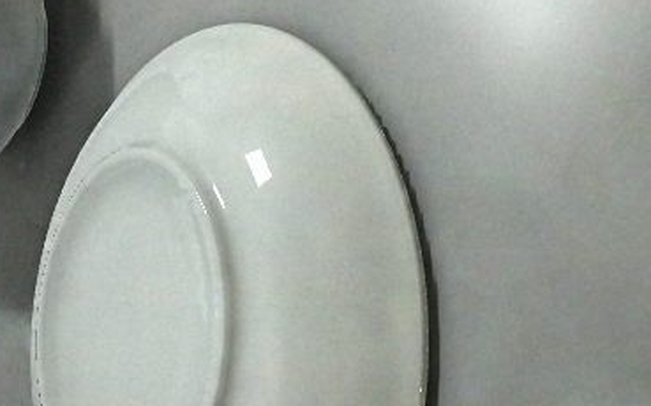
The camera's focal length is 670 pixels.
From the camera's point of view, how much farther is the spot at pixel (69, 366) than the spot at pixel (200, 392) in millimetres?
50 mm.

Estimate how far from the lens the spot at pixel (291, 66) is. In millimetres, please.
193 mm.

I'd like the distance from the camera to the spot at pixel (291, 373). In millimetres, please.
165 mm.

Which one is closer to the lens, the spot at pixel (25, 216) or the spot at pixel (76, 300), in this image?
The spot at pixel (76, 300).

